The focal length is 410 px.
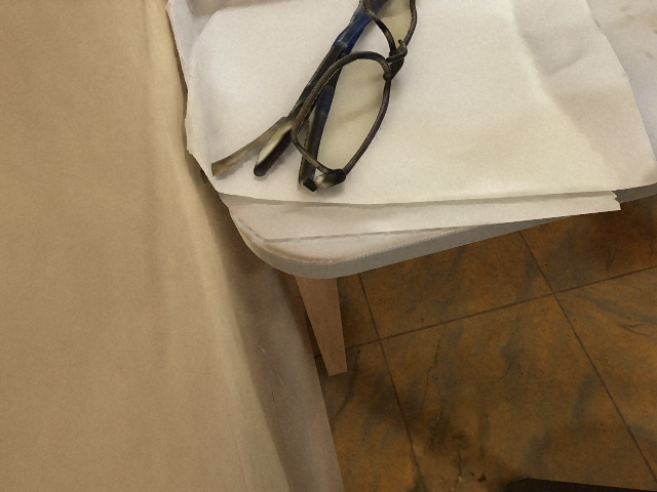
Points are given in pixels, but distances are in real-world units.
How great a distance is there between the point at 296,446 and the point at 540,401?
2.358 ft

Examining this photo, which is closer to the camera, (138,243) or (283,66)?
(138,243)

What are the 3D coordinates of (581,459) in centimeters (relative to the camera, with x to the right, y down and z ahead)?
(47.2, 40.0, 76.1)

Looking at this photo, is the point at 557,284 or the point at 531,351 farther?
the point at 557,284

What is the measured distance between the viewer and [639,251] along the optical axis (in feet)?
3.106

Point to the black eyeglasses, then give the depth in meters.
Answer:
(322,141), 0.172 meters

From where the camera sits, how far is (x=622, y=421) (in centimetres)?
78.6

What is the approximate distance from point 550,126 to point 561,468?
81.3cm

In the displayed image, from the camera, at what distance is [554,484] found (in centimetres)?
61.6

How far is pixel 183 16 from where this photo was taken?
0.218 metres

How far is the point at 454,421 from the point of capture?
80.5 cm

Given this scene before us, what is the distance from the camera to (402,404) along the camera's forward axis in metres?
0.826

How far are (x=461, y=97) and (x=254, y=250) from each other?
122mm

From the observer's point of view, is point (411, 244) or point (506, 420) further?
point (506, 420)

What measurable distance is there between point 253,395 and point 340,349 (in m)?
0.516

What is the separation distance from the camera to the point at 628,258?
94.0 centimetres

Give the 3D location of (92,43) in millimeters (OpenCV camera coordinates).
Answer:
(-58, -50, 100)

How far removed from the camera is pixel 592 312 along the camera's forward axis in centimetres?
88.8
